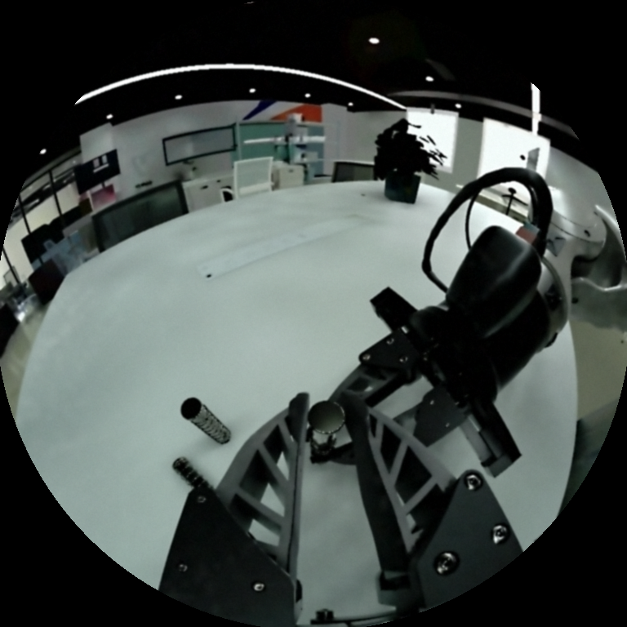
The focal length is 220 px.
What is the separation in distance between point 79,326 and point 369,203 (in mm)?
896

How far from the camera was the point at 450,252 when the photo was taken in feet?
1.385

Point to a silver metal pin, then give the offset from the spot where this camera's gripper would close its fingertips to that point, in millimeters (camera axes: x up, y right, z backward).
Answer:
[327, 414], offset (0, 1, 9)

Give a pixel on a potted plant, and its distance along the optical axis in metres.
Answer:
[402,147], 0.551 metres

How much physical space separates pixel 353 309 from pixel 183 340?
0.710 feet

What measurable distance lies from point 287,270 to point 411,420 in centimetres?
27.5

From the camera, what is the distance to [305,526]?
0.336 feet

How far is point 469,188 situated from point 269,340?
0.735ft

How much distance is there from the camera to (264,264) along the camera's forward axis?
359 mm

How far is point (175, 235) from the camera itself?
0.516m

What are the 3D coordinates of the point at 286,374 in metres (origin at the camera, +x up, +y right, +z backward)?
(-0.059, -0.026, -0.204)

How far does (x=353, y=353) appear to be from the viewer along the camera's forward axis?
223 mm

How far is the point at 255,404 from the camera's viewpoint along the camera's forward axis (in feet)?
0.588

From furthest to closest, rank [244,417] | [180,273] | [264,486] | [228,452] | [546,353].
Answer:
[180,273]
[546,353]
[244,417]
[228,452]
[264,486]

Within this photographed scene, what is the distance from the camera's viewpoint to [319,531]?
10.0 centimetres

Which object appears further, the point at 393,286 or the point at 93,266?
the point at 93,266

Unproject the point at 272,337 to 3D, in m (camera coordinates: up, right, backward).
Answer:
(-0.027, -0.046, -0.239)

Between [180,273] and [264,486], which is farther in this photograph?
[180,273]

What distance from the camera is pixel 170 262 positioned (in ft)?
1.273
